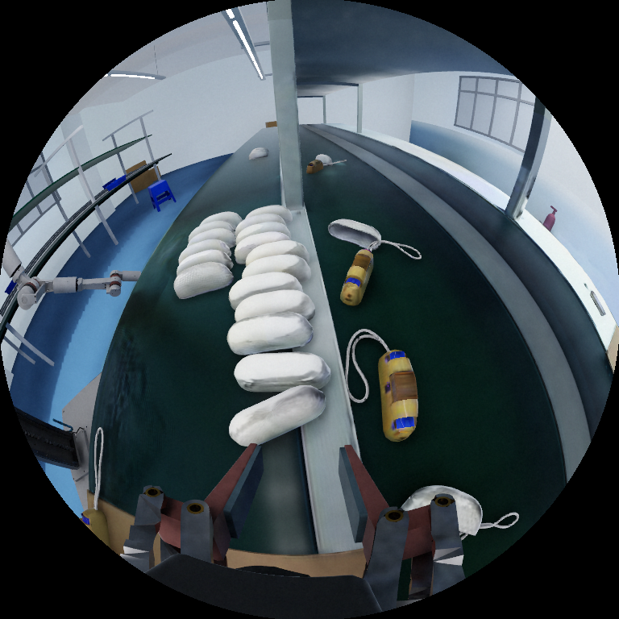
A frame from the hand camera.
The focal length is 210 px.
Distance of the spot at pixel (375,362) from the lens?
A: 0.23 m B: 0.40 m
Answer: A
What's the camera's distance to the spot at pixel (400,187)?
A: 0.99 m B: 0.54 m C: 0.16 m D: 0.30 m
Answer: B
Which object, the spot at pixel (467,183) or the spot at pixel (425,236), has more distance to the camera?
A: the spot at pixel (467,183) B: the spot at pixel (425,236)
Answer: A
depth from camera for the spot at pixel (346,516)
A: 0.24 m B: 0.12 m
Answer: B
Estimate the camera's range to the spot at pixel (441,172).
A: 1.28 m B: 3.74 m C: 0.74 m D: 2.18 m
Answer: C
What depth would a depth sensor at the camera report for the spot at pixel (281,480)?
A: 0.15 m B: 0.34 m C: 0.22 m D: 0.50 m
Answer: A
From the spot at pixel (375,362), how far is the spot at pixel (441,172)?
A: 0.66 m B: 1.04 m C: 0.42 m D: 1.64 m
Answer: B
